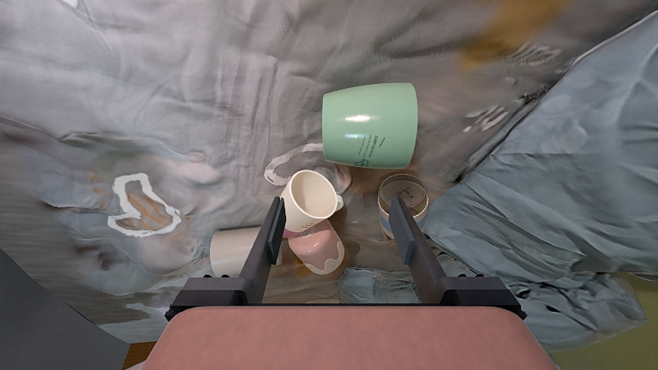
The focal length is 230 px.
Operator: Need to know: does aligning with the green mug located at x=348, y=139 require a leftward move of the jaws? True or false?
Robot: False.
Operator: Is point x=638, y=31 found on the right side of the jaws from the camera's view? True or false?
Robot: True.
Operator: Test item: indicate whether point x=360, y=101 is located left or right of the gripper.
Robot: right
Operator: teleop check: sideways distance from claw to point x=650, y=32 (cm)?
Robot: right 28.1
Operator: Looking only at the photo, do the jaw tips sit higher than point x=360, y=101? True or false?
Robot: False.
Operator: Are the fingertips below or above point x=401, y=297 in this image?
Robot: Above.
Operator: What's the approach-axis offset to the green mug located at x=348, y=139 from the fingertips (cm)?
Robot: 7.5
